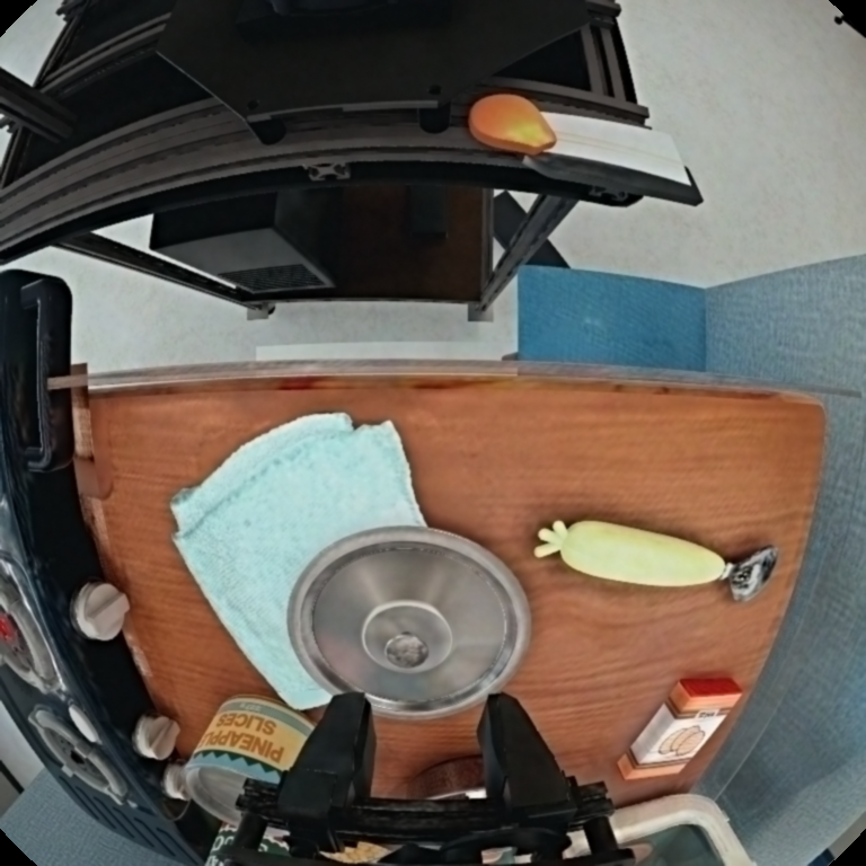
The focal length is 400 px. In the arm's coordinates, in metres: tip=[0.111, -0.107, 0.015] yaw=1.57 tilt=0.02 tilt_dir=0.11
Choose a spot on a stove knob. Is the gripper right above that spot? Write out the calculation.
Stove knob: at (107, 606)
Where the gripper would land: (429, 654)
Offset right in the picture: about -0.157 m
Offset up in the picture: about 0.006 m
Picture right, in the arm's axes = (cos(yaw), sin(yaw)) = (cos(1.57), sin(1.57)) = (0.001, 1.000)
Picture up, in the arm's axes = (-sin(yaw), cos(yaw)) = (-1.000, 0.001)
Move = offset right * picture right + offset up * picture up = -0.157 * (0.001, 1.000) + 0.006 * (-1.000, 0.001) = (-0.006, -0.157) m
Goal = tip + move = (0.111, -0.107) + (-0.006, -0.157) = (0.105, -0.264) m
Distance to move = sqrt((-0.006)^2 + (-0.157)^2) = 0.157 m
Lined up (within 0.02 m)? 0.157 >= 0.02, so no
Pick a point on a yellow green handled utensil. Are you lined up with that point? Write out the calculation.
Yellow green handled utensil: at (645, 551)
Where the gripper would land: (429, 654)
Offset right in the picture: about 0.081 m
Offset up in the picture: about 0.048 m
Picture right, in the arm's axes = (cos(yaw), sin(yaw)) = (cos(1.57), sin(1.57)) = (0.001, 1.000)
Picture up, in the arm's axes = (-sin(yaw), cos(yaw)) = (-1.000, 0.001)
Move = offset right * picture right + offset up * picture up = 0.081 * (0.001, 1.000) + 0.048 * (-1.000, 0.001) = (-0.048, 0.081) m
Goal = tip + move = (0.111, -0.107) + (-0.048, 0.081) = (0.063, -0.026) m
Distance to move = sqrt((-0.048)^2 + 0.081^2) = 0.094 m
Lined up (within 0.02 m)? 0.094 >= 0.02, so no
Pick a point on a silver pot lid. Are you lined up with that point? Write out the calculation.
Silver pot lid: at (382, 641)
Where the gripper would land: (429, 654)
Offset right in the picture: about -0.018 m
Offset up in the picture: about 0.007 m
Picture right, in the arm's axes = (cos(yaw), sin(yaw)) = (cos(1.57), sin(1.57)) = (0.001, 1.000)
Picture up, in the arm's axes = (-sin(yaw), cos(yaw)) = (-1.000, 0.001)
Move = offset right * picture right + offset up * picture up = -0.018 * (0.001, 1.000) + 0.007 * (-1.000, 0.001) = (-0.007, -0.018) m
Goal = tip + move = (0.111, -0.107) + (-0.007, -0.018) = (0.104, -0.125) m
Distance to move = sqrt((-0.007)^2 + (-0.018)^2) = 0.019 m
Lined up (within 0.02 m)? 0.019 < 0.02, so yes
